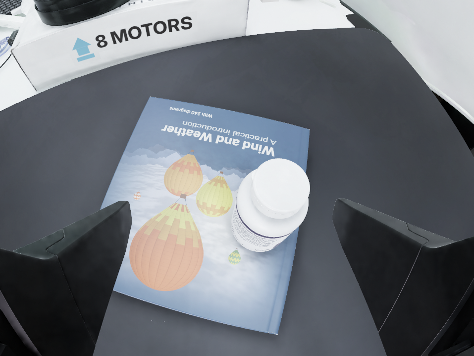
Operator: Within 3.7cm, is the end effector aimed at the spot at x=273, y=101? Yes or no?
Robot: No.
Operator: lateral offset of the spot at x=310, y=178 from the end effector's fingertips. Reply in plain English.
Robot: It's 12.1cm to the right.
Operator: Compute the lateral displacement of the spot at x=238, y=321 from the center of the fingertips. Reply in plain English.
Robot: Maybe 1.7cm to the right.
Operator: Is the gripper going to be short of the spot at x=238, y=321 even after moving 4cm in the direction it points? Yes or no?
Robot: Yes.
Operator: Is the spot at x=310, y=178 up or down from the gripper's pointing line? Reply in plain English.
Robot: You'd move down.
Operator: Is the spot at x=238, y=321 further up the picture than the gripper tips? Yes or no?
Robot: No.
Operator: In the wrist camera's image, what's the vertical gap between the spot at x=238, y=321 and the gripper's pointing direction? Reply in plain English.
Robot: 15.2cm down in the tool frame.
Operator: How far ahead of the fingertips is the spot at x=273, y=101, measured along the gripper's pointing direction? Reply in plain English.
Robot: 31.0cm forward.
